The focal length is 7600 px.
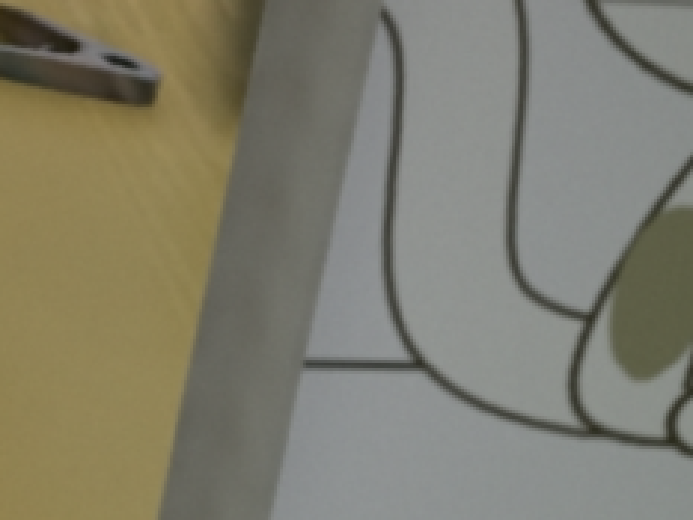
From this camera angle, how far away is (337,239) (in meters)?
1.244

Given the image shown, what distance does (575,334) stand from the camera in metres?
1.267

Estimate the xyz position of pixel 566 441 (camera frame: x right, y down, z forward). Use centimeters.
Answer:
(3.7, 3.1, 127.8)

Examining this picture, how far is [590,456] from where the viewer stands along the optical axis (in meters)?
1.281

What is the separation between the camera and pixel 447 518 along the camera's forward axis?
128.0 cm

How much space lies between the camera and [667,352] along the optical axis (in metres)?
1.275

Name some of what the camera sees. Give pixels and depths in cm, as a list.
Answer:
- grey clothespin [60, 69]: 216.1 cm

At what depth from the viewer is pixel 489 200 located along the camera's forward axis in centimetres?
124.8

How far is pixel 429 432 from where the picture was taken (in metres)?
1.269

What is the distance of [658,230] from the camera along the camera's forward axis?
1261mm
